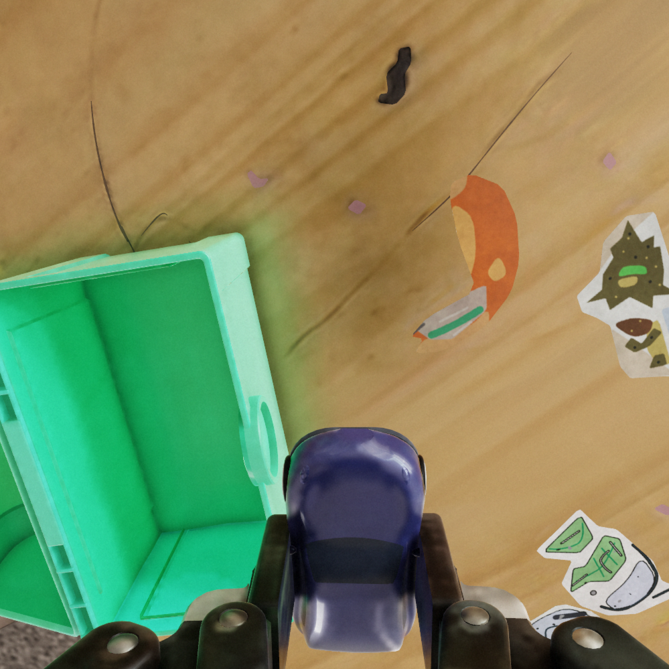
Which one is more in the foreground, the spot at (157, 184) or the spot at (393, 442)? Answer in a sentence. The closer one is the spot at (393, 442).
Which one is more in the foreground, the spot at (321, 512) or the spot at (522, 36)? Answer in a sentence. The closer one is the spot at (321, 512).
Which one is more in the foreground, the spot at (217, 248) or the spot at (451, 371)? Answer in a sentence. The closer one is the spot at (217, 248).
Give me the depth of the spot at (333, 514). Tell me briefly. Estimated at 14.3 cm.
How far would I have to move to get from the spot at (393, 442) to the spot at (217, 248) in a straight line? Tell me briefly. Approximately 9.8 cm.
